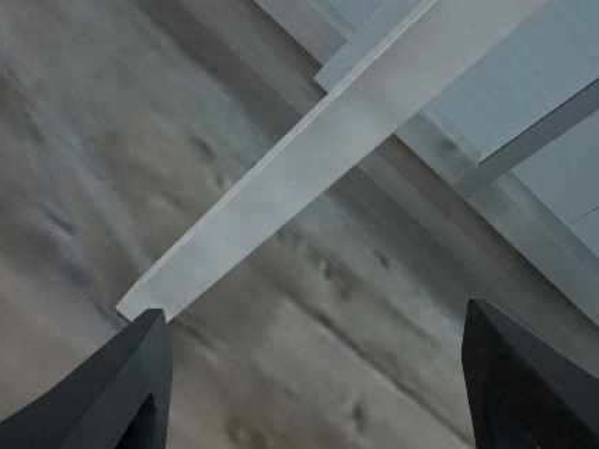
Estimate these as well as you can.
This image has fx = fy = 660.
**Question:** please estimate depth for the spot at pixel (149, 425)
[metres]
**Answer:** 0.106 m.

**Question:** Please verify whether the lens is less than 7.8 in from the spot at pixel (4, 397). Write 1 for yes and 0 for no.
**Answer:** 0

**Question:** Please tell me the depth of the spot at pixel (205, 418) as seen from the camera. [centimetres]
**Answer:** 57.7 cm.

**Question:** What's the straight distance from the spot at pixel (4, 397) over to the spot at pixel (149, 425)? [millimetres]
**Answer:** 433 mm.

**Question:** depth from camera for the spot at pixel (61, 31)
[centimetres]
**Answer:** 71.0 cm.

